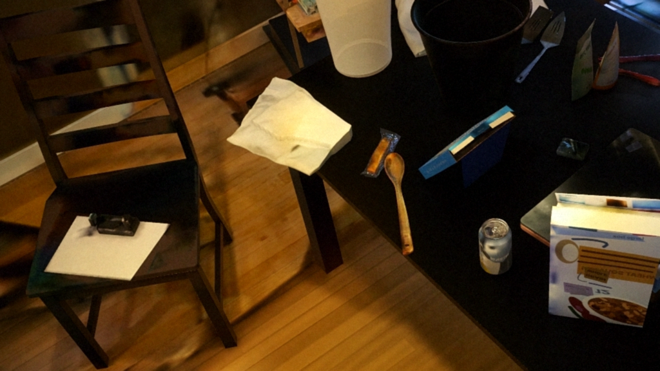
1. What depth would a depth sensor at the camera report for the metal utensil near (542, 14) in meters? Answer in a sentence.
The distance between the lens and the metal utensil near (542, 14) is 2.25 m.
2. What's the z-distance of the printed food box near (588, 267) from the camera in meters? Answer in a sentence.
Seen from the camera, the printed food box near (588, 267) lies at a depth of 1.51 m.
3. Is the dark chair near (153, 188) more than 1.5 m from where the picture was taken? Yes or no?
Yes.
